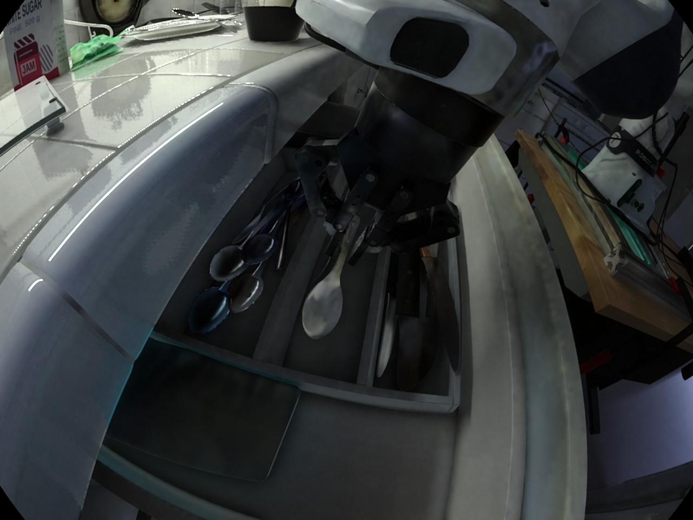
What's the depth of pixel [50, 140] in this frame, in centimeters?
about 9.5cm
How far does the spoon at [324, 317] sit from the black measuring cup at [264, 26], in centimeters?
about 34.0cm
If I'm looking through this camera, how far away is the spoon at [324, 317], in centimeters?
about 22.7cm
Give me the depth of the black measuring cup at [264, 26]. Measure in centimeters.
about 25.4cm
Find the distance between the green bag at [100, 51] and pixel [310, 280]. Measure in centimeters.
about 46.2cm
